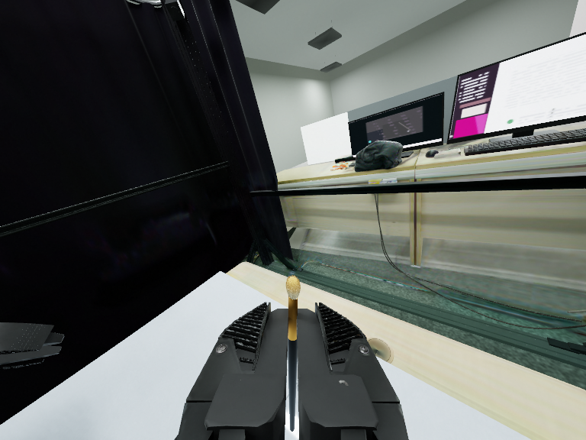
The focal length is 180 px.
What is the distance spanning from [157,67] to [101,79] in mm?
405

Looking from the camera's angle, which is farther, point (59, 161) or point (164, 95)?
point (164, 95)

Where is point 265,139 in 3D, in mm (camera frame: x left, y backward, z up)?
(181, -1201, 523)

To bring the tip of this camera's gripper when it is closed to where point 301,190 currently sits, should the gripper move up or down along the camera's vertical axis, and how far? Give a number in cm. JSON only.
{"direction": "up", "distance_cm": 26.2}

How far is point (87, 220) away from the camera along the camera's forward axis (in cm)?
111.2

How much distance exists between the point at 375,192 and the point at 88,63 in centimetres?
170.3

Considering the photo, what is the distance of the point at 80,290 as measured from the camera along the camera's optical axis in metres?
1.140

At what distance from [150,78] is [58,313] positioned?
1567 millimetres

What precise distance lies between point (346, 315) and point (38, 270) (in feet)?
5.386

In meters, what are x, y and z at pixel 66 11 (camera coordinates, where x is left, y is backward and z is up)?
(1.167, -0.954, 1.077)

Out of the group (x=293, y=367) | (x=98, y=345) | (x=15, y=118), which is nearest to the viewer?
(x=293, y=367)

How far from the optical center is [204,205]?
1.582 m

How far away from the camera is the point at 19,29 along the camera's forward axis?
2.851ft

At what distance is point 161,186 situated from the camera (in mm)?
1068

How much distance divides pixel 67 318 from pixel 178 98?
5.339ft

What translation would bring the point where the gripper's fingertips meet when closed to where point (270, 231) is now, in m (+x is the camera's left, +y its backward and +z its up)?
(0.215, -1.625, -0.032)

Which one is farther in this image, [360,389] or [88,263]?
[88,263]

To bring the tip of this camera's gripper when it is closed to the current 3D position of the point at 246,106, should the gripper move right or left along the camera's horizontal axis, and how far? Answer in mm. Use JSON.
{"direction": "left", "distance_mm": 294}

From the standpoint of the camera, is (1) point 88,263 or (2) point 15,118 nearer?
(2) point 15,118

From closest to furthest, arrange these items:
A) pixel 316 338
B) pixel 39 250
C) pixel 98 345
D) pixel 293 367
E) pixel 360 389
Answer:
1. pixel 360 389
2. pixel 316 338
3. pixel 293 367
4. pixel 39 250
5. pixel 98 345

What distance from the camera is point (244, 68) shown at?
1066 mm

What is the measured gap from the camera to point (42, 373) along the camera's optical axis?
41.37 inches

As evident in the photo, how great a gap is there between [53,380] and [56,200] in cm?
104.8

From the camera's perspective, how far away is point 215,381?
0.078 metres

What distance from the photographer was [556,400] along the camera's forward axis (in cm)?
23.8

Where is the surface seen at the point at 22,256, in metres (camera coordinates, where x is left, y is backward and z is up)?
(1.434, -0.981, -0.192)

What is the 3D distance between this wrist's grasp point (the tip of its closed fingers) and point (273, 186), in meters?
1.261
